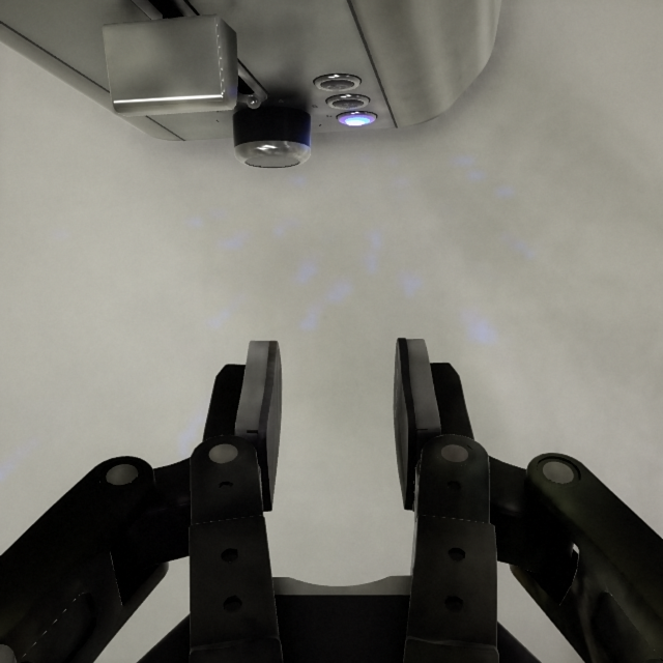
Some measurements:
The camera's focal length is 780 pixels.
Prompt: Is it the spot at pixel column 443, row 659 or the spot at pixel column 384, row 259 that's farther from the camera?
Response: Looks like the spot at pixel column 384, row 259.

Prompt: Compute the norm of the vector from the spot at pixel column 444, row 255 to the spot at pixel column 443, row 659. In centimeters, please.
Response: I get 21.4 centimeters.

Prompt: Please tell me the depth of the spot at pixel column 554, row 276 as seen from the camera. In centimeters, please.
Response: The depth is 29.5 centimeters.

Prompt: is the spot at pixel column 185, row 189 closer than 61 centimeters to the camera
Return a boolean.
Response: true

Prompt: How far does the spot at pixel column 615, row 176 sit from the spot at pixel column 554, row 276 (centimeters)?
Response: Somewhere around 4.2 centimeters.

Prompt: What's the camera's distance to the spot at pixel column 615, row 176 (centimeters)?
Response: 28.8 centimeters, roughly.

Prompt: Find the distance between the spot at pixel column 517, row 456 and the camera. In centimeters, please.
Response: Somewhere near 30.4 centimeters.

